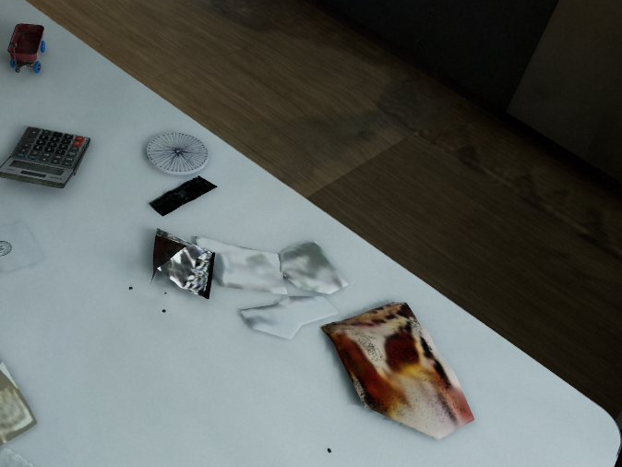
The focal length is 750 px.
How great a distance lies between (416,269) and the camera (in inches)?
87.05

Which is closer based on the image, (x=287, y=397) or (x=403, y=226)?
(x=287, y=397)

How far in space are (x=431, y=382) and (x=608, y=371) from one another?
128.2 cm

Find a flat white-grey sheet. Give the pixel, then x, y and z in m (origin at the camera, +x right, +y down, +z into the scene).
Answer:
(259,276), at (-0.075, 0.063, 1.088)

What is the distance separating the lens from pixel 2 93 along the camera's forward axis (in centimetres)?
127.6

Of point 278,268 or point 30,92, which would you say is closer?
point 278,268

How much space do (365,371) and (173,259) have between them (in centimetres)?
30.9

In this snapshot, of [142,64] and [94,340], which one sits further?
[142,64]

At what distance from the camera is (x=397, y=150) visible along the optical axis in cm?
259.8

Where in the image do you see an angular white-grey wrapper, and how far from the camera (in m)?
(285, 324), 1.034 m

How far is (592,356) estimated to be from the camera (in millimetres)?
2096

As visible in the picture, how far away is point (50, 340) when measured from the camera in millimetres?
950

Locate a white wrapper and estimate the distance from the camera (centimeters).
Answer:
[309,267], 111.2 centimeters

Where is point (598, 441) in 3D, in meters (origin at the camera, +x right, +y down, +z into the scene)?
(0.382, 0.277, 0.998)

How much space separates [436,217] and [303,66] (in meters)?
0.860

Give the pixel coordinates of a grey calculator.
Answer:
[36, 154]

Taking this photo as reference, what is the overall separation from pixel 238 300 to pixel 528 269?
146.0cm

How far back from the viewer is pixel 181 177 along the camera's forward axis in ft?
3.973

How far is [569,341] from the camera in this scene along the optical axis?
2.119m

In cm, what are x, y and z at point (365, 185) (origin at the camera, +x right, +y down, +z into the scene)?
(17.8, -15.6, 243.9)

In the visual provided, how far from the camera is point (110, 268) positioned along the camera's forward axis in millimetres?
1052
